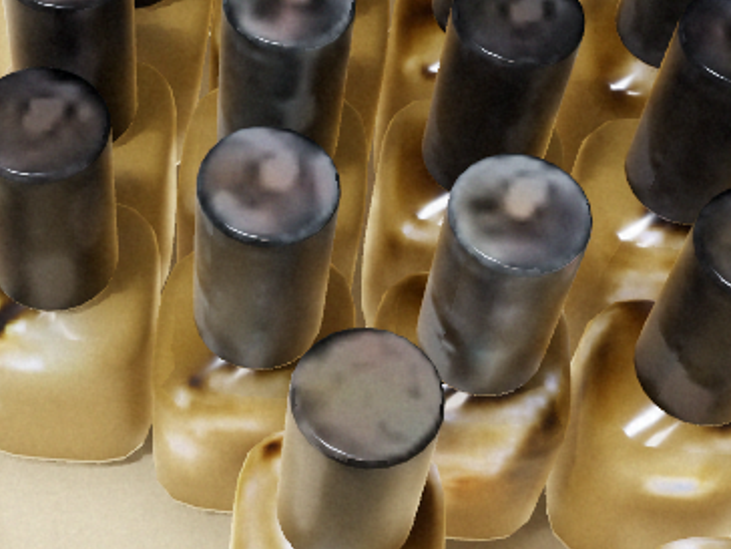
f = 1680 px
[request] Find out if the point at (292, 59) is farther than 40 cm from the camera
True or false?
[reply] False.
[request] How far back from the lens is the point at (308, 99)?
[reply] 20 cm.
[request] The point at (340, 61): less than 40 cm from camera? True or false?
[reply] True.
[request] Depth estimate for the point at (509, 399), please.
[reply] 20 cm.
[request] How far away from the viewer does the point at (83, 364) sit?
[reply] 20 cm.
